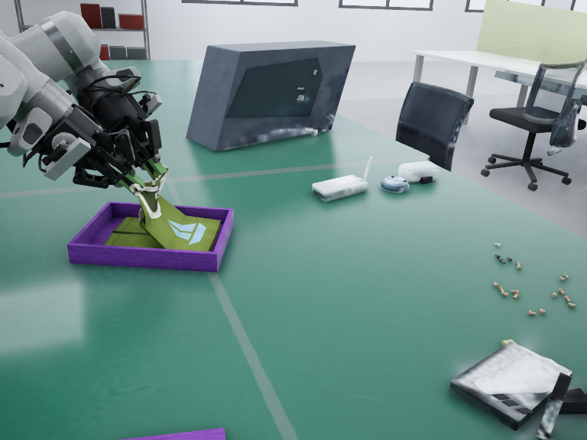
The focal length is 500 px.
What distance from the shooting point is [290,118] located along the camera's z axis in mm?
1708

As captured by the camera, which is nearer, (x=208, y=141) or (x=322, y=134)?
(x=208, y=141)

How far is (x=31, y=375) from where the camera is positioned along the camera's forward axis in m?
0.674

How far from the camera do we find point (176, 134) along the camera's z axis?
1.729 metres

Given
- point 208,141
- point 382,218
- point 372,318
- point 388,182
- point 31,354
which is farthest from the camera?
point 208,141

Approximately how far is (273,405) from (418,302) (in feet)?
1.139

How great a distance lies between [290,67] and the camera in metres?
1.630

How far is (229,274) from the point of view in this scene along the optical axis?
0.926 m

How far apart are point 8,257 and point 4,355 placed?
0.970 feet

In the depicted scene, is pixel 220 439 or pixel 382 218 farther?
pixel 382 218

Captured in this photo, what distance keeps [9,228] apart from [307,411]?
2.535 feet

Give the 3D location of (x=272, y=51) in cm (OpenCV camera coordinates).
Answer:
(-6.6, -52.7, 156.6)

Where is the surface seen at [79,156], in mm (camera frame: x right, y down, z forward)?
(-326, -98, 766)

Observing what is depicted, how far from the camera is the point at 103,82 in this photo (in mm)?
963

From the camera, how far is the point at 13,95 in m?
0.704

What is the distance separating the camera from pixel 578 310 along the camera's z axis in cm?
87.3

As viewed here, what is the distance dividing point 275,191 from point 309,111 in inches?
21.63
